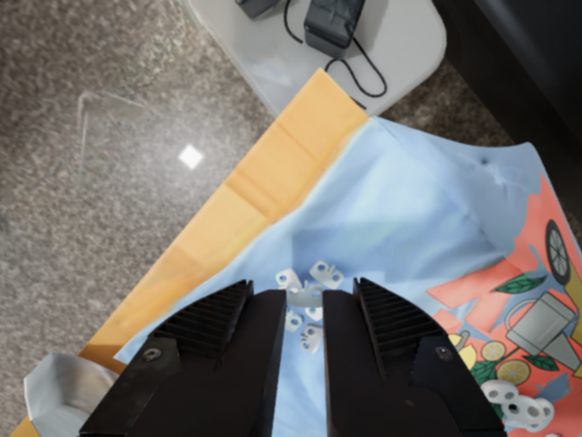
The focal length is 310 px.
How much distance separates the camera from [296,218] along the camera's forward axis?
16.0cm

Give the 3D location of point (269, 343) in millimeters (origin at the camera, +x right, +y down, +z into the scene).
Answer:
(-6, 39, 96)

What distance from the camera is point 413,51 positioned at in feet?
1.18

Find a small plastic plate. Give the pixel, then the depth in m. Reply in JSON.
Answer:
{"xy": [298, 300], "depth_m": 0.140}

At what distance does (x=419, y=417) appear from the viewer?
0.07 metres

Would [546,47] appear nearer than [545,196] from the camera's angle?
No

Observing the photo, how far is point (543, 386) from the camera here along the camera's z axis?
0.18 metres

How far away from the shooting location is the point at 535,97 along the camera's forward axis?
1.322 ft

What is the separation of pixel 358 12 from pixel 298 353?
0.32m

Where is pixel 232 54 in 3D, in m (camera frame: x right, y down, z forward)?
(-0.069, -0.199, 0.377)

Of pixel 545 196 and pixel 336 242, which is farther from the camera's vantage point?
pixel 545 196

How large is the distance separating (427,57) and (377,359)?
389 millimetres

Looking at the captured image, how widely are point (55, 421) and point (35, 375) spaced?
35 millimetres

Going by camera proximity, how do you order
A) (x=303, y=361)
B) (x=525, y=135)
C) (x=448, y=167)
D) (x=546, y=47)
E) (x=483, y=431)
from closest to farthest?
1. (x=483, y=431)
2. (x=448, y=167)
3. (x=303, y=361)
4. (x=546, y=47)
5. (x=525, y=135)

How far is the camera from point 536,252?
0.17 meters

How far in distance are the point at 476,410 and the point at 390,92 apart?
37.7cm

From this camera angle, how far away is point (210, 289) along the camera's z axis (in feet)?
0.57

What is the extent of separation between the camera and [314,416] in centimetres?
20.0
